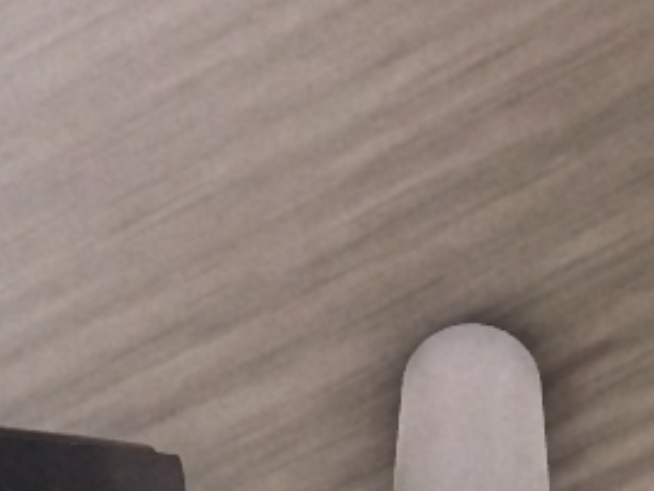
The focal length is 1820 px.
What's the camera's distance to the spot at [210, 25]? approx. 11.3 cm
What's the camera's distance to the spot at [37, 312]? approx. 12.0 cm
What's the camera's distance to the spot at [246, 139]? approx. 11.5 cm
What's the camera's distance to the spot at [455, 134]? approx. 11.4 cm
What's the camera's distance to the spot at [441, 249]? approx. 11.7 cm
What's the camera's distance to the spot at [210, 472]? approx. 12.3 cm
